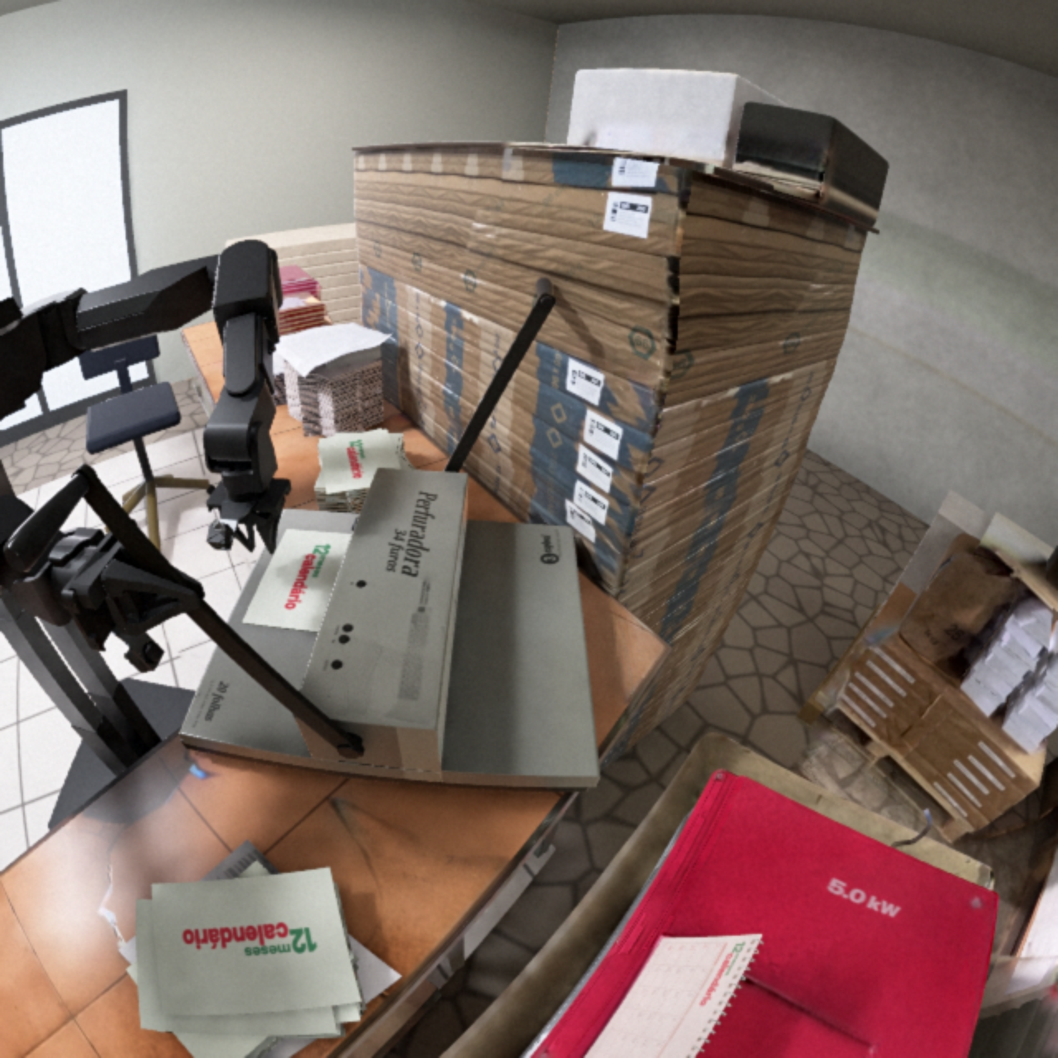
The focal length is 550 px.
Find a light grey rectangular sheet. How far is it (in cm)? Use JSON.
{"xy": [376, 982], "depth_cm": 37.8}
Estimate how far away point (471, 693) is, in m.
0.60
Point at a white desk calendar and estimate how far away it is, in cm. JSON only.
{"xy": [681, 1020], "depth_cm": 29.3}
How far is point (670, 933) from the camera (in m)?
0.43
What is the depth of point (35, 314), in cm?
51.8
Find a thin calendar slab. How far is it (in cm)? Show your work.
Pixel: (346, 453)
Edge pixels: (322, 466), (396, 455)
Size in pixels = √((396 − 322)² + (466 − 455)²) = 75 px
Real size ≈ 14.0 cm
Distance = focal length × real size / size in pixels = 550 × 14.0 / 75 = 102.7 cm
